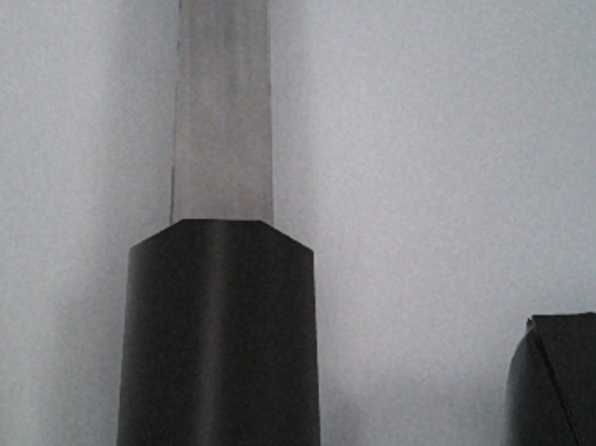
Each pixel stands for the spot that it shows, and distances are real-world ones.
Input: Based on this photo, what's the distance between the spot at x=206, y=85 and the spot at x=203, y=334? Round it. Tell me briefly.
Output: roughly 3 cm
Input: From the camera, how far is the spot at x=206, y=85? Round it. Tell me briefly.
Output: Its depth is about 11 cm.
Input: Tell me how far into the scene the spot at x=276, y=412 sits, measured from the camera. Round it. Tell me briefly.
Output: About 9 cm.
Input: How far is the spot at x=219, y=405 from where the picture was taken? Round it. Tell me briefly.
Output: 9 cm or so.
